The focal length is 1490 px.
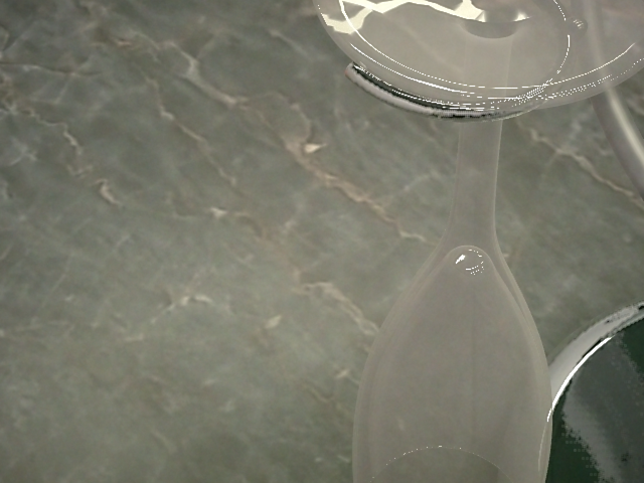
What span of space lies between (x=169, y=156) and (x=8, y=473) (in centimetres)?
14.0

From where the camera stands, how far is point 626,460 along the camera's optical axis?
455 mm

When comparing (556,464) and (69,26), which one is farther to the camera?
(69,26)

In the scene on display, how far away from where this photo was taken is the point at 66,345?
51.8 centimetres

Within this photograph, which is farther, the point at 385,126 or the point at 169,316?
the point at 385,126

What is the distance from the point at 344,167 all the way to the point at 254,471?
130 mm

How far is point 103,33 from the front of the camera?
0.607 meters

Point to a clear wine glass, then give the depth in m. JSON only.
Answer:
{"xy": [471, 415], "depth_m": 0.354}

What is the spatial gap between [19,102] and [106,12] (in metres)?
0.057

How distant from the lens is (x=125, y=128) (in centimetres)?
57.6

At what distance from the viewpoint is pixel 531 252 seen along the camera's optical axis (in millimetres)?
531

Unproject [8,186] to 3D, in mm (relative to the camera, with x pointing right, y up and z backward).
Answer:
(-118, 21, -562)

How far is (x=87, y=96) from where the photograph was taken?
1.925 feet

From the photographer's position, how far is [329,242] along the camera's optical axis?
21.21 inches

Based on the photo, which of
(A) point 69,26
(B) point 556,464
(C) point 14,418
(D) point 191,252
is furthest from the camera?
(A) point 69,26

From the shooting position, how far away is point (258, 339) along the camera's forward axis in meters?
0.515

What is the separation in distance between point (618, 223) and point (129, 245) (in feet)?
0.582

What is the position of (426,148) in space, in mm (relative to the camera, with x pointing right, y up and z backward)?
(39, 35, -562)
